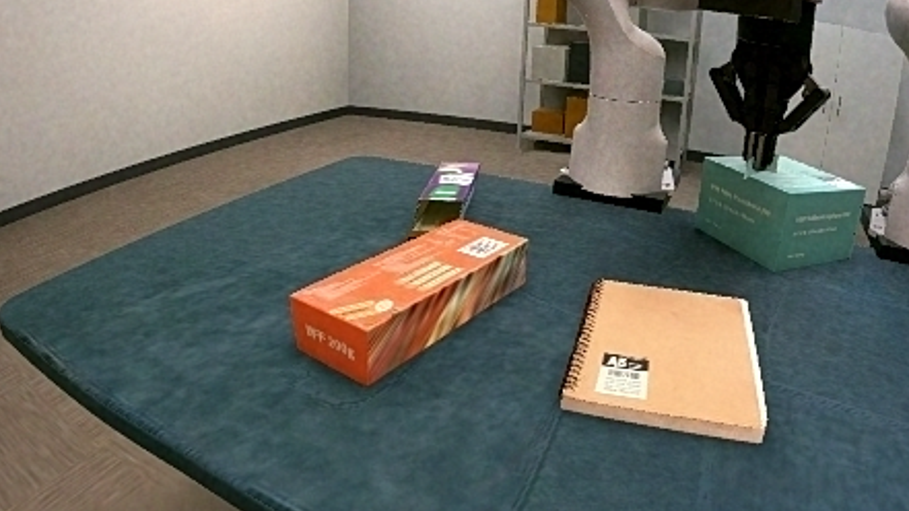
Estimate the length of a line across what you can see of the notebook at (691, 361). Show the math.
Actual size: about 15.5 cm
Edge pixels: (577, 342), (760, 373)
Size in pixels = sqrt((760 - 577)^2 + (373 - 342)^2) = 186 px
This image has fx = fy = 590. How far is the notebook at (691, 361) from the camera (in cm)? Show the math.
Depth = focal length * actual size / size in pixels = 590 * 15.5 / 186 = 49.2 cm
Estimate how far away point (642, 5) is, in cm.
79.8
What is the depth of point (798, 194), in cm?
64.3
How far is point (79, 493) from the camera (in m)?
1.065
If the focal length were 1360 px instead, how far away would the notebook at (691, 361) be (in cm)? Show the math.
Depth = focal length * actual size / size in pixels = 1360 * 15.5 / 186 = 113.3 cm
